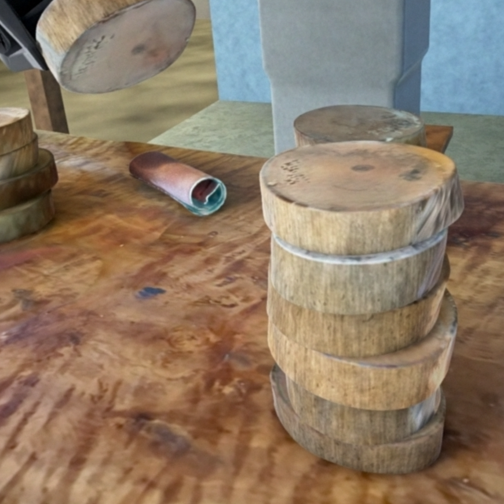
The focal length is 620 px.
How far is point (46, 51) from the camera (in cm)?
26.7
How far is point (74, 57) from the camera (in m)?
0.264
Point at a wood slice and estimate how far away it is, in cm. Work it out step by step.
Location: (384, 185)
Edges: (262, 205), (461, 189)
Size in pixels = √((461 − 262)² + (205 − 189)²) = 200 px
True size ≈ 7.3 cm
Distance from the camera = focal length × true size / size in pixels = 620 × 7.3 / 200 = 22.6 cm
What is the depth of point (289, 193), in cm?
22.0
